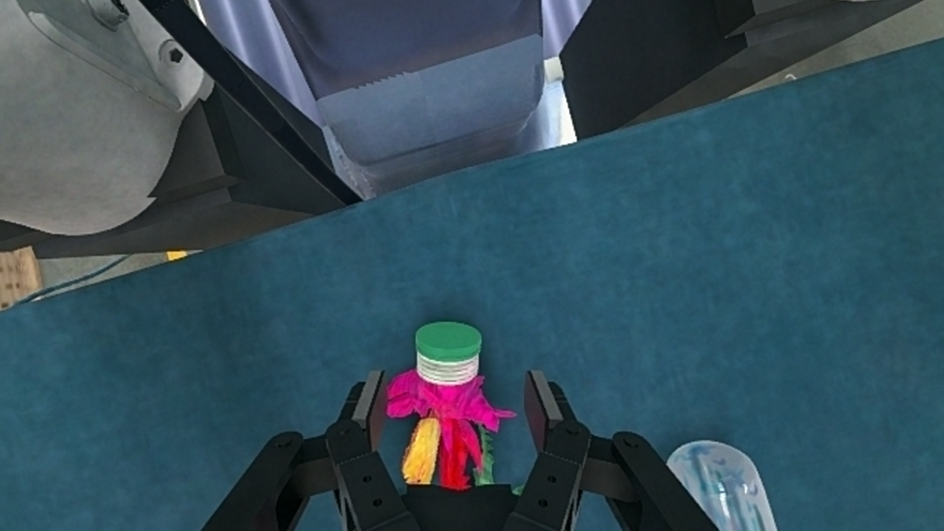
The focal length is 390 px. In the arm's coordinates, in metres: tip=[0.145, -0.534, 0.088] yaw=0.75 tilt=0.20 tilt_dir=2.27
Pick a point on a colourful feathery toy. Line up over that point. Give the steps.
Colourful feathery toy: pixel (445, 385)
Going straight down, the gripper lands at: (454, 357)
Gap right in the picture ≈ -0.005 m
Gap up in the picture ≈ -0.020 m
Picture right, in the arm's axes = (cos(yaw), sin(yaw)) = (cos(0.75), sin(0.75)) = (0.732, 0.682)
Picture up, in the arm's axes = (-sin(yaw), cos(yaw)) = (-0.682, 0.732)
Move = gap right * picture right + gap up * picture up = -0.005 * (0.732, 0.682) + (-0.020) * (-0.682, 0.732) = (0.010, -0.018) m
Target = tip + move = (0.145, -0.534) + (0.010, -0.018) = (0.155, -0.552) m
Length of the move = sqrt(0.010^2 + (-0.018)^2) = 0.021 m
Lined up before moving (within 0.02 m)? 0.021 >= 0.02, so no
